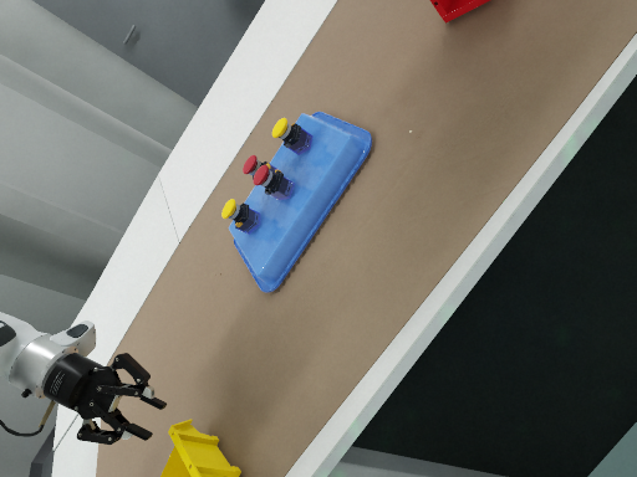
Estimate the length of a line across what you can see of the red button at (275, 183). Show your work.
Actual span ≈ 7.1 cm
Edges: (255, 174), (292, 191)
Apparent span = sqrt((292 - 255)^2 + (191 - 174)^2) = 41 px
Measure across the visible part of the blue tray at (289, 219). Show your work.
Actual span ≈ 32.5 cm
Edges: (246, 266), (343, 120)
Apparent span = sqrt((343 - 246)^2 + (266 - 120)^2) = 175 px
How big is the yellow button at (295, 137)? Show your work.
Actual span ≈ 7.5 cm
Edges: (275, 124), (310, 148)
Apparent span = sqrt((310 - 275)^2 + (148 - 124)^2) = 42 px
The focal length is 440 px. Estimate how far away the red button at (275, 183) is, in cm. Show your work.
Distance = focal length * actual span / apparent span = 440 * 7.1 / 41 = 76.2 cm
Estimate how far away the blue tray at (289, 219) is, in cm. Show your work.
Distance = focal length * actual span / apparent span = 440 * 32.5 / 175 = 81.7 cm
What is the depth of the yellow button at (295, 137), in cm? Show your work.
Distance = focal length * actual span / apparent span = 440 * 7.5 / 42 = 78.6 cm
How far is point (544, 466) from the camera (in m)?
1.01
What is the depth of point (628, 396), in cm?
94.7
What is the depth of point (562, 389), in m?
1.05
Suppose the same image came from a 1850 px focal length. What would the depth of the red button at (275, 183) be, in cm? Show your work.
Distance = focal length * actual span / apparent span = 1850 * 7.1 / 41 = 320.4 cm
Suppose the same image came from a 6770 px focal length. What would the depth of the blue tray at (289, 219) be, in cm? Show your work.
Distance = focal length * actual span / apparent span = 6770 * 32.5 / 175 = 1257.3 cm
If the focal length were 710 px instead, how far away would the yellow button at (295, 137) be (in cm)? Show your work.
Distance = focal length * actual span / apparent span = 710 * 7.5 / 42 = 126.8 cm
